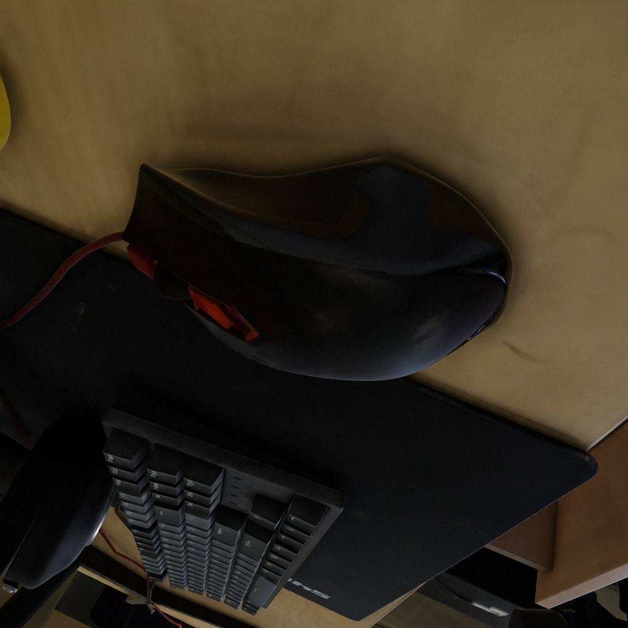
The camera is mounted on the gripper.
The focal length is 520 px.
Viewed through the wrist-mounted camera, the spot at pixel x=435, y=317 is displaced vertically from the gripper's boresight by 3 centimetres up.
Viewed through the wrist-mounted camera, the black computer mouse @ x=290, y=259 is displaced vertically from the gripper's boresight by 4 centimetres up.
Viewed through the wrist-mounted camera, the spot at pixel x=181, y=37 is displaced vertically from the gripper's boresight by 9 centimetres up.
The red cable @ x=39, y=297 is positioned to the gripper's left.
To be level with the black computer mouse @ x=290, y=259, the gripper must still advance 5 centimetres.
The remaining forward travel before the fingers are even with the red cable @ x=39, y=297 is 16 centimetres.
